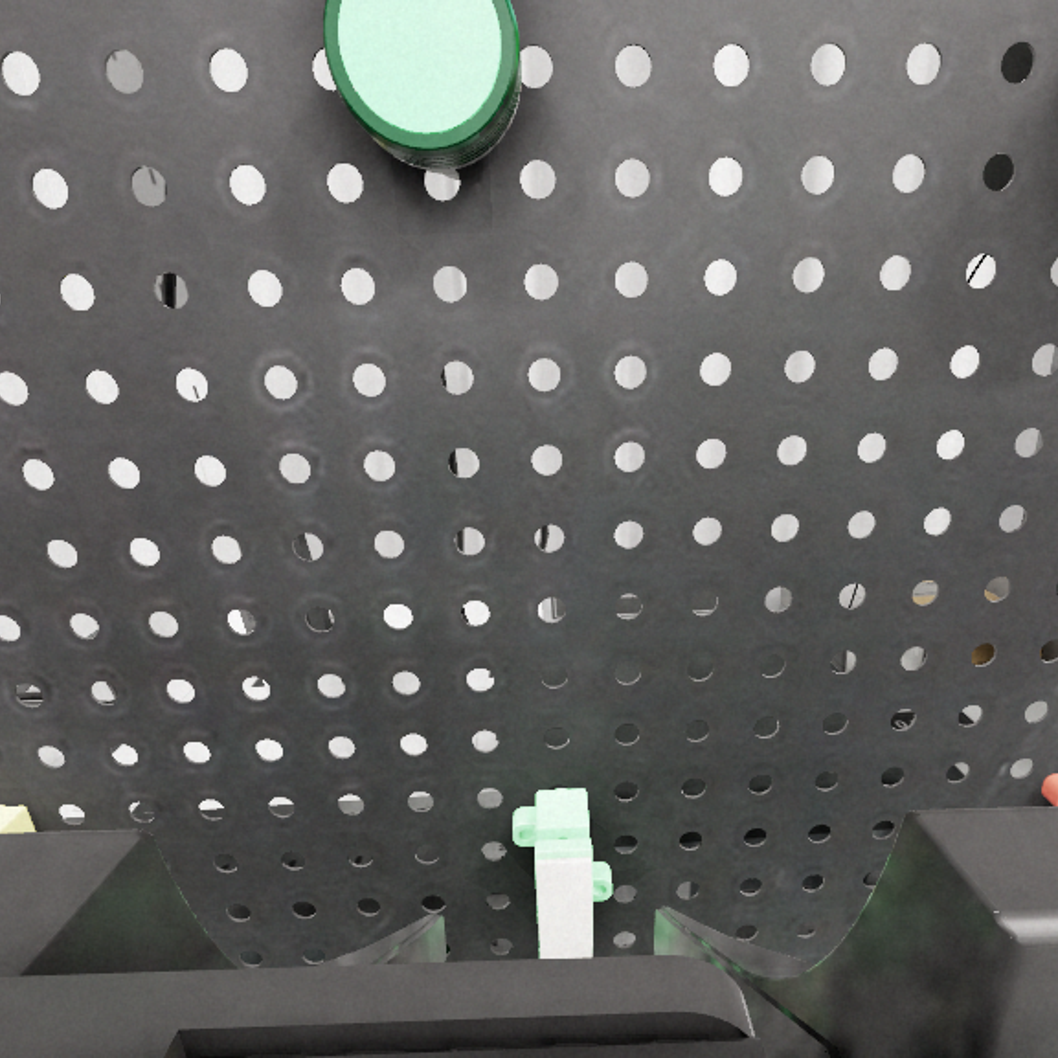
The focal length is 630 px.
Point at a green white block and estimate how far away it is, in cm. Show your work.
Location: (575, 937)
Edges: (536, 898), (593, 898)
Span in pixels = 593 − 536 = 57 px
Physical span ≈ 1.2 cm
Depth = focal length × physical span / span in pixels = 630 × 1.2 / 57 = 13.3 cm
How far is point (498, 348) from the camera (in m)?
0.114
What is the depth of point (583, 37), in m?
0.100
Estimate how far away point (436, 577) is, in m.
0.128
